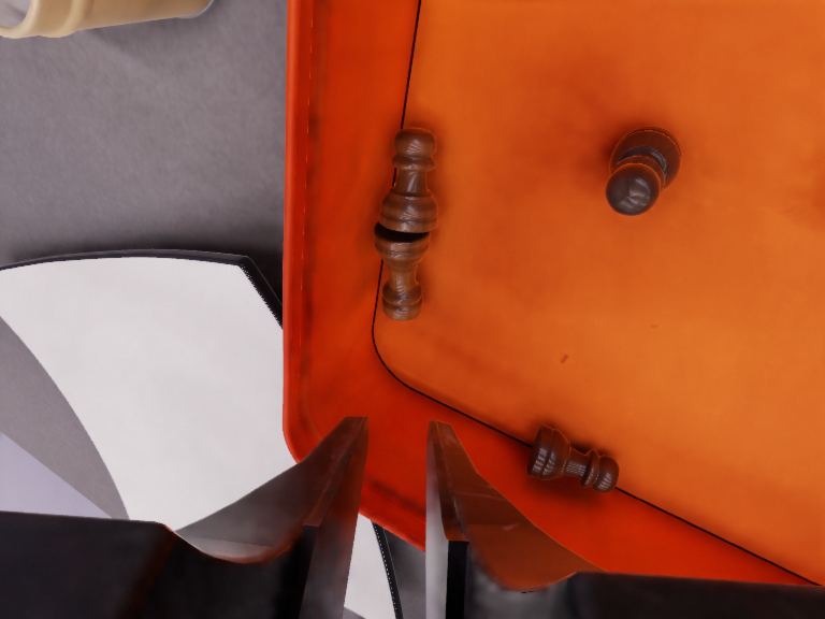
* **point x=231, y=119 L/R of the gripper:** Left
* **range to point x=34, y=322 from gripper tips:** 25.8 centimetres
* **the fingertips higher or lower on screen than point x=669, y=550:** Higher
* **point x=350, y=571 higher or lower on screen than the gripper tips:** Lower
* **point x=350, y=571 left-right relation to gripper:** Left
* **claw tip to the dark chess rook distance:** 4.8 centimetres
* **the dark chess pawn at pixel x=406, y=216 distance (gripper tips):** 5.5 centimetres
